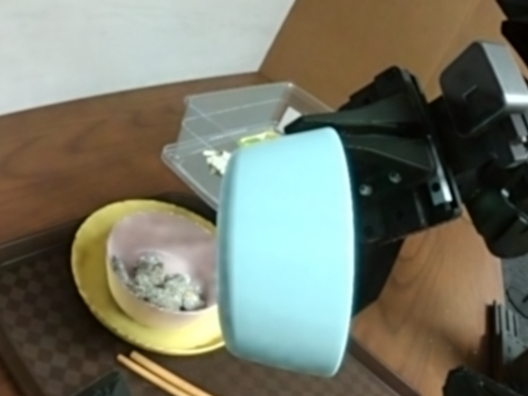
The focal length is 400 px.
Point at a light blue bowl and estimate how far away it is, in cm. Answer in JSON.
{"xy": [299, 263], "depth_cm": 13.4}
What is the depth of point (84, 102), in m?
0.571
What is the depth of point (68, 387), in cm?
24.2
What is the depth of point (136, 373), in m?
0.282
